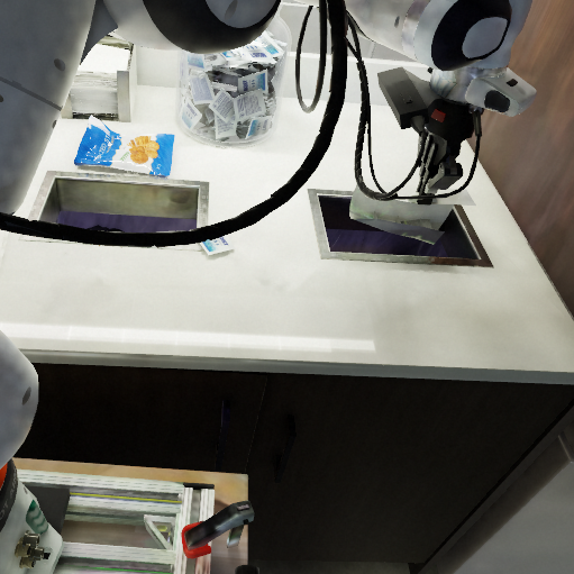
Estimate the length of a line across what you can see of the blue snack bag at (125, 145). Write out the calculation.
True span ≈ 16.7 cm
Endpoints: (82, 140), (172, 151)
Span in the image = √((172 − 82)² + (151 − 140)²) = 91 px
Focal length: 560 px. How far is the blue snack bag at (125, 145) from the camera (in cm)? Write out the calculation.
Depth = focal length × true span / span in the image = 560 × 16.7 / 91 = 102.8 cm
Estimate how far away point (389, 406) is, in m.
0.832
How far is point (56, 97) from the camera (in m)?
0.349
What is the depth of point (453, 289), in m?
0.868
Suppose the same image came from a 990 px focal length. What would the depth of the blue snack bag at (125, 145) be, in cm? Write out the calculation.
Depth = focal length × true span / span in the image = 990 × 16.7 / 91 = 181.7 cm
